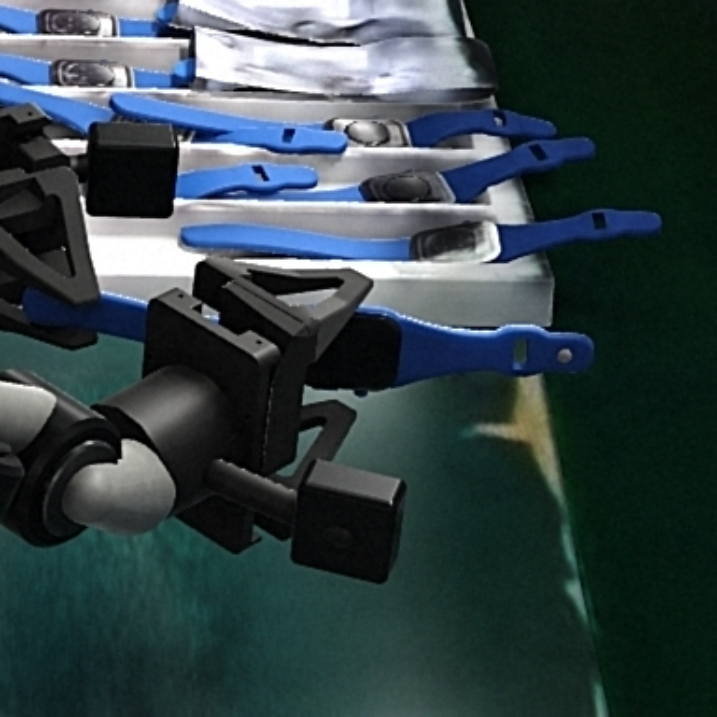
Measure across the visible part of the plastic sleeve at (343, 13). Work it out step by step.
Actual span ≈ 17.3 cm
Opposite edges: (164, 5), (464, 20)
Span in the image = √((464 - 164)² + (20 - 5)²) = 300 px
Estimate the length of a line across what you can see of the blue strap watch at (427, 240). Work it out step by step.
Actual span ≈ 22.5 cm
Opposite edges: (229, 248), (659, 232)
Span in the image = √((659 - 229)² + (248 - 232)²) = 430 px
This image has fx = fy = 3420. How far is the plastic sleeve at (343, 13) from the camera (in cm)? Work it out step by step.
Depth = focal length · actual span / span in the image = 3420 · 17.3 / 300 = 197.2 cm
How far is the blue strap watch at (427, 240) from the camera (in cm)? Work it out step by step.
Depth = focal length · actual span / span in the image = 3420 · 22.5 / 430 = 179.0 cm
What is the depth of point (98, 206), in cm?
161.0
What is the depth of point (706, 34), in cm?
208.5
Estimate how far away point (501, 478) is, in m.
1.679
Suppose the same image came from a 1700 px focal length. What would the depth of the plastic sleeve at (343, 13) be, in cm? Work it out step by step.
Depth = focal length · actual span / span in the image = 1700 · 17.3 / 300 = 98.0 cm
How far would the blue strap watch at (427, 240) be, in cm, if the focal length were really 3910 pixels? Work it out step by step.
Depth = focal length · actual span / span in the image = 3910 · 22.5 / 430 = 204.6 cm
